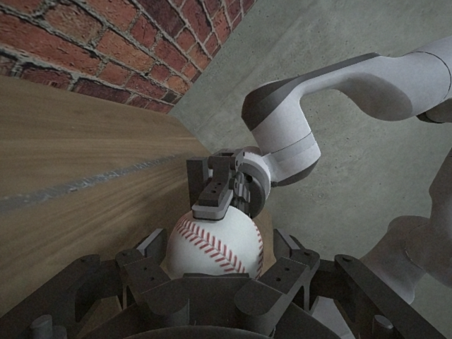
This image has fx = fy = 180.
**Question:** which direction should the robot hand go, and how much, to face the spot at (426, 98) straight on
Roughly is fine.
**Answer:** 0.33 m right, then 0.17 m up

**Question:** Where is the spot at (42, 174) left-right relative to the gripper fingers, and how far? Roughly is fine.
**Answer:** 0.25 m left

**Question:** Is 0.4 m more than the distance from the fingertips to the spot at (64, 217)?
**Answer:** yes

**Question:** Work out how far the spot at (42, 174) is from the camera's viewpoint. Roughly is fine.
**Answer:** 0.25 m

**Question:** How far above or below the gripper's pointing line does the spot at (42, 174) sit in the in-hand camera? Roughly is fine.
**Answer:** 0.05 m up

